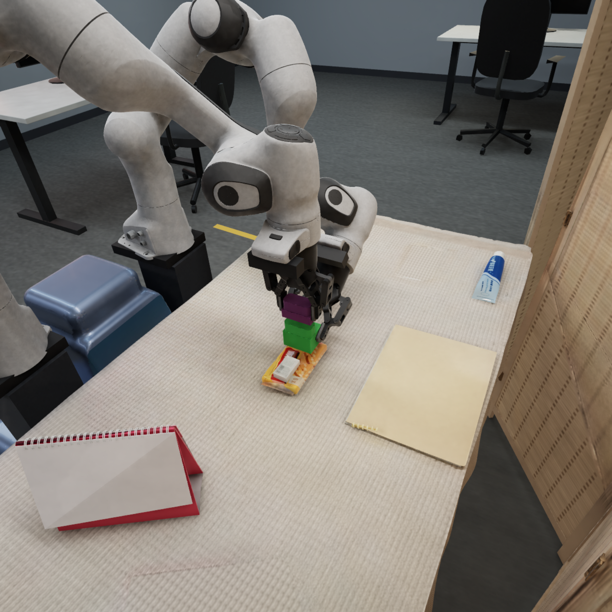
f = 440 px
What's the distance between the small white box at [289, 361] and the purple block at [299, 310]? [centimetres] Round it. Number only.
12

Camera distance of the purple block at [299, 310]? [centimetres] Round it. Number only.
83

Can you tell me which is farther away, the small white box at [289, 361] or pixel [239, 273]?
pixel [239, 273]

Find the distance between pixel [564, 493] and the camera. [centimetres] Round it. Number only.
124

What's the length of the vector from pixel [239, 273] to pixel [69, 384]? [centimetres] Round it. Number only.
48

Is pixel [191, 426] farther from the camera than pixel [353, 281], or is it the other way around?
pixel [353, 281]

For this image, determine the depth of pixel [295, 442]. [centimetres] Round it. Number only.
78

